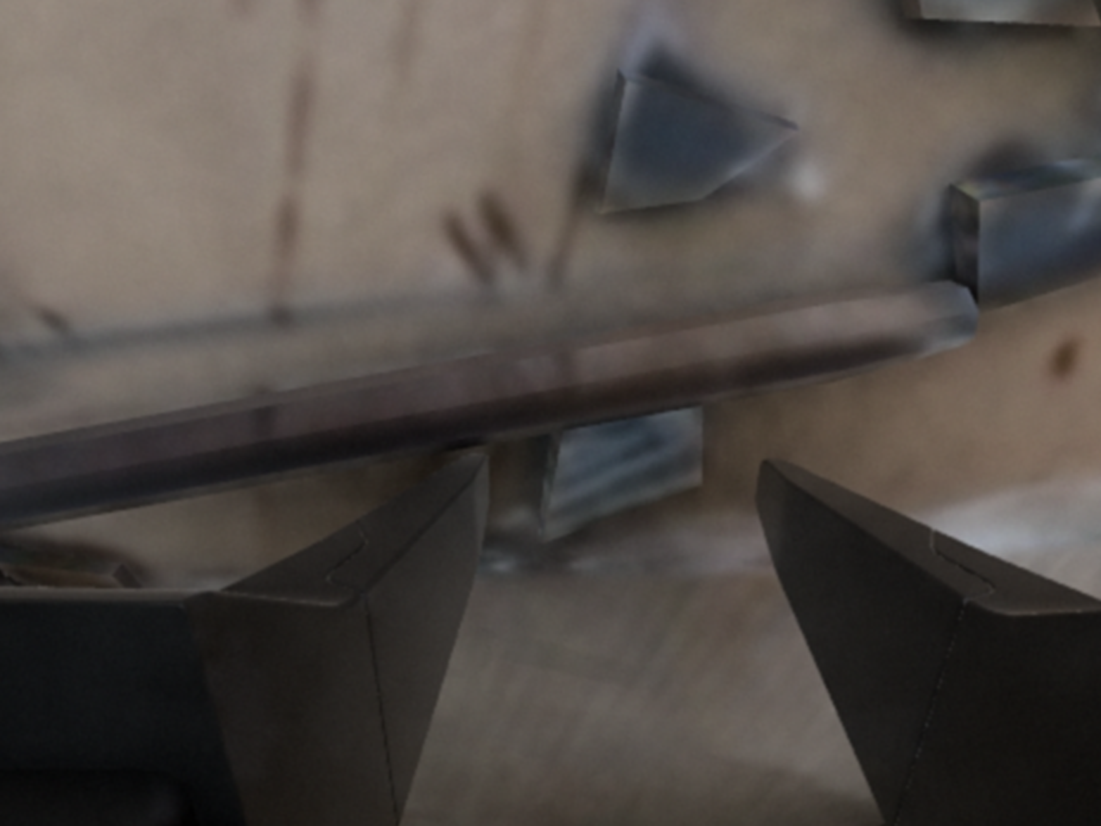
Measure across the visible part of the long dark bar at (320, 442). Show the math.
Actual span ≈ 1.5 cm
Edge pixels: (310, 386), (326, 474)
Apparent span = √((326 − 310)² + (474 − 386)²) = 89 px
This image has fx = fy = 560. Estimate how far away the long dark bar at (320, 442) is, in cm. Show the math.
Depth = focal length × actual span ÷ apparent span = 560 × 1.5 ÷ 89 = 9.4 cm
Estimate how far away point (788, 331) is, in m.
0.091
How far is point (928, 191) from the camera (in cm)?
9.5
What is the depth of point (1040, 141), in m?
0.092
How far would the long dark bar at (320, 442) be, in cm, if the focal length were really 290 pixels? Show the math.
Depth = focal length × actual span ÷ apparent span = 290 × 1.5 ÷ 89 = 4.9 cm
